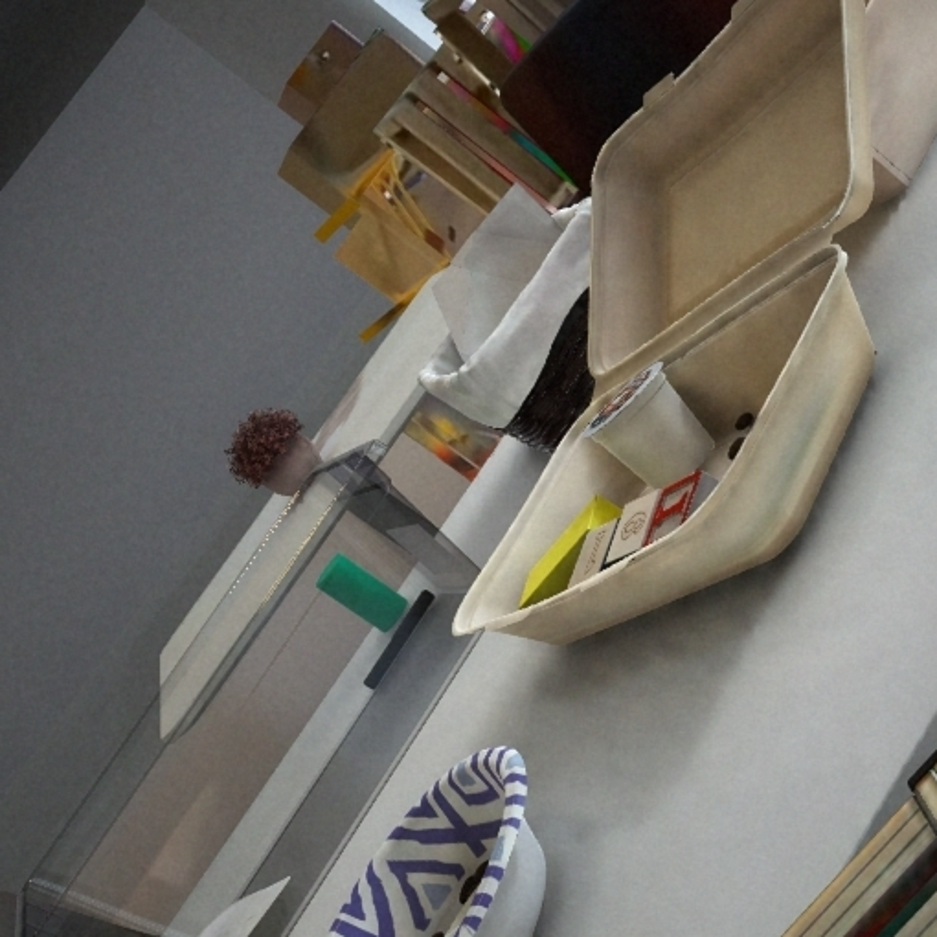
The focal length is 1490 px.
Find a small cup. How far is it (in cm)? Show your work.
Position in the image: (675, 445)
Endpoints: (624, 463), (685, 403)
Size in pixels = sqrt((685 - 624)**2 + (463 - 403)**2) = 86 px
Actual size ~ 3.9 cm
Distance from the camera = focal length * actual size / size in pixels = 1490 * 3.9 / 86 = 67.6 cm
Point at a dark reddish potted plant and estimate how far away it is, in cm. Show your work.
Position in the image: (258, 458)
Endpoints: (246, 481), (299, 420)
Size in pixels = sqrt((299 - 246)**2 + (481 - 420)**2) = 81 px
Actual size ~ 11.8 cm
Distance from the camera = focal length * actual size / size in pixels = 1490 * 11.8 / 81 = 217.1 cm
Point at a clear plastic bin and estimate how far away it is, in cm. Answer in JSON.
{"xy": [305, 708], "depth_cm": 80.7}
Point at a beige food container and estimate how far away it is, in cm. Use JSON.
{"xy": [748, 302], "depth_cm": 65.4}
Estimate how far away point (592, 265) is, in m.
0.810
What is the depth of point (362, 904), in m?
0.623
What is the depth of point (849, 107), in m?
0.608
